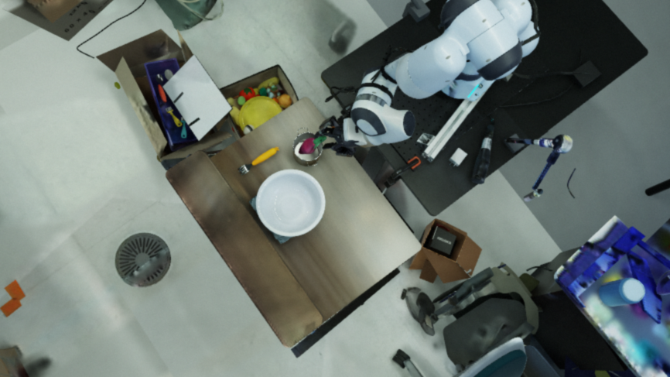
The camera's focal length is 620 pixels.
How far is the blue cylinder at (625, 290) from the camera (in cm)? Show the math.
Real size ≈ 13.7 cm
Edge pixels: (599, 295), (644, 288)
Size in pixels = sqrt((644 - 599)^2 + (295 - 288)^2) = 46 px
Depth = focal length * real size / size in pixels = 620 * 13.7 / 46 = 184.7 cm
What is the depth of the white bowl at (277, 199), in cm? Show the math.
Real size ≈ 20.7 cm
Edge pixels: (256, 203), (324, 203)
Size in pixels = 324 - 256 = 68 px
Depth = focal length * real size / size in pixels = 620 * 20.7 / 68 = 188.7 cm
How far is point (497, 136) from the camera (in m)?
2.048
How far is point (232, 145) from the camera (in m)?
2.003
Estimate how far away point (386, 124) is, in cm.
166.9
